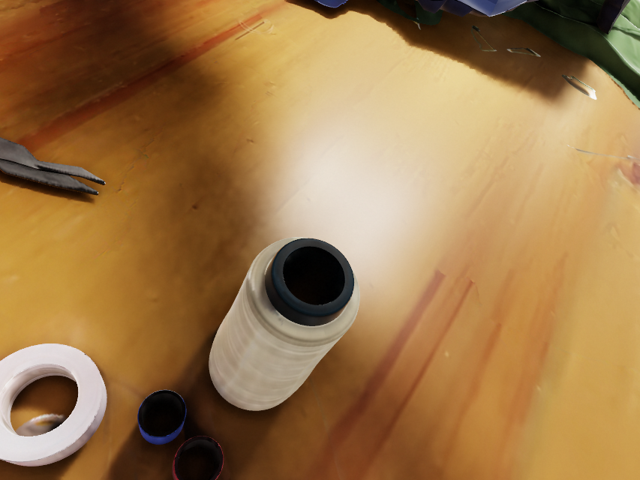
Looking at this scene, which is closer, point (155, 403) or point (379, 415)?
point (155, 403)

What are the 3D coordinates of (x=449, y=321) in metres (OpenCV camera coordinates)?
(0.098, 0.062, 0.330)

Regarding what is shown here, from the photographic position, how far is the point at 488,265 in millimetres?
371

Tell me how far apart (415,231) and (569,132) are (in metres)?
0.291

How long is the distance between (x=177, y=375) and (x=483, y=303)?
0.234 meters

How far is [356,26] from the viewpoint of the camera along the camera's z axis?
1.611ft

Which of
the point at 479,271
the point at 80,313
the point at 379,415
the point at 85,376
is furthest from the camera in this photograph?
the point at 479,271

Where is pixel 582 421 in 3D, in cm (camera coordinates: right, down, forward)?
(19.4, 13.5, 32.1)

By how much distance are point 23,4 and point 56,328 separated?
0.279 metres

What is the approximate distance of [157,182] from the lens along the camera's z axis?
0.315m

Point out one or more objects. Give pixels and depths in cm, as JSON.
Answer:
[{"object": "cream thread cone", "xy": [280, 340], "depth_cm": 16.4}, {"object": "red cylinder", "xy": [191, 442], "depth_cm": 21.7}, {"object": "blue cylinder", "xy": [170, 398], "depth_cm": 23.1}]

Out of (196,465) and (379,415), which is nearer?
(196,465)

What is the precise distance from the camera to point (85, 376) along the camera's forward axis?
0.222 meters

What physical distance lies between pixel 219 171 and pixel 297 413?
183 millimetres

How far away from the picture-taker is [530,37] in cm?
61.0

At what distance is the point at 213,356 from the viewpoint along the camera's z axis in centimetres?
23.4

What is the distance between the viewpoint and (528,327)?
1.149ft

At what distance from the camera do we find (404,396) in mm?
290
